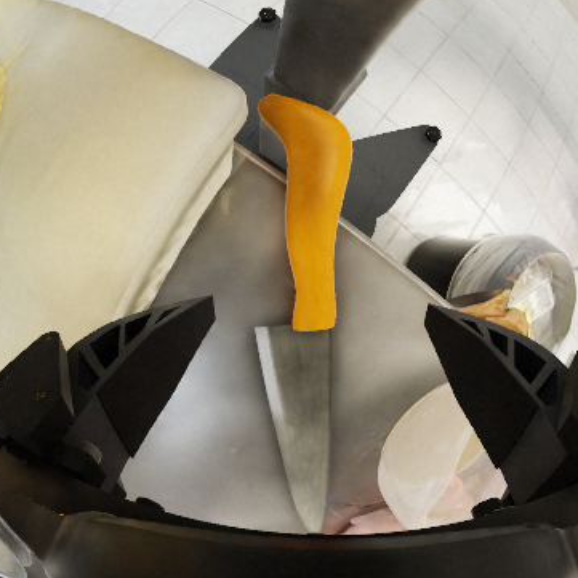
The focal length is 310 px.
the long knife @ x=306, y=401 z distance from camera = 199 millimetres
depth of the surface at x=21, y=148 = 121 millimetres
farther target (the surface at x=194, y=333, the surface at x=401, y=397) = The surface at x=401, y=397
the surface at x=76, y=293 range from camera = 139 millimetres
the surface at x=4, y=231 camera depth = 129 millimetres
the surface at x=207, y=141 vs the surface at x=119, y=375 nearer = The surface at x=119, y=375
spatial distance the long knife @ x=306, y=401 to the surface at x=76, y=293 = 158 millimetres
